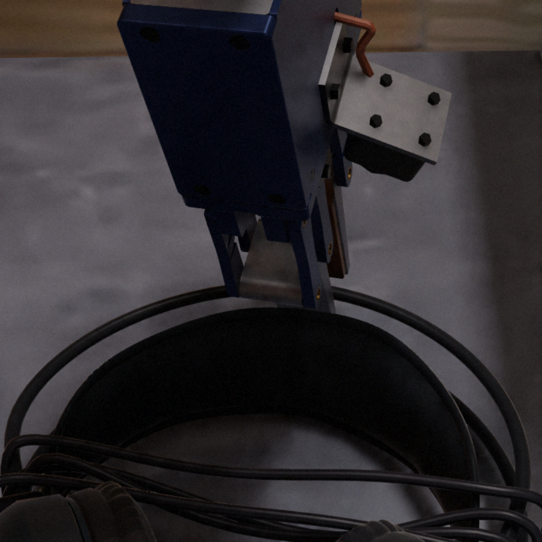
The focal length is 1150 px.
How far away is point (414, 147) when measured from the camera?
1.134 ft

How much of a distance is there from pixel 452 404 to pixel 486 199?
0.559ft

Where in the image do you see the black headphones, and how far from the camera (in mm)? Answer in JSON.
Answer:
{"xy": [334, 348], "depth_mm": 420}

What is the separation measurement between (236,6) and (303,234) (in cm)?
9.4

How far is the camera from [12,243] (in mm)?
534

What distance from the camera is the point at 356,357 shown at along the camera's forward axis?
0.415m

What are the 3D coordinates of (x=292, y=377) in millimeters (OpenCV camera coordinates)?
(8, 40, 430)

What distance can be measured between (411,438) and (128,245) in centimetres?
18.2

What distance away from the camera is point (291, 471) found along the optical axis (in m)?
0.372

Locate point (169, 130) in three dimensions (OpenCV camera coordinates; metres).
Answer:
(-0.028, -0.039, 0.317)

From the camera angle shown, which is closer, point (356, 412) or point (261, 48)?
point (261, 48)

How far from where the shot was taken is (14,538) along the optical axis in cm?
30.3

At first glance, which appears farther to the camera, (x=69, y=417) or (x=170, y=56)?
(x=69, y=417)

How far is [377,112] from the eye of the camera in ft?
1.140

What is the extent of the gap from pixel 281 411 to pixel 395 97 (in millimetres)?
146

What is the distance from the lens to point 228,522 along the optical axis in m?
0.361

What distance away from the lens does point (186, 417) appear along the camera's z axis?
1.439 feet
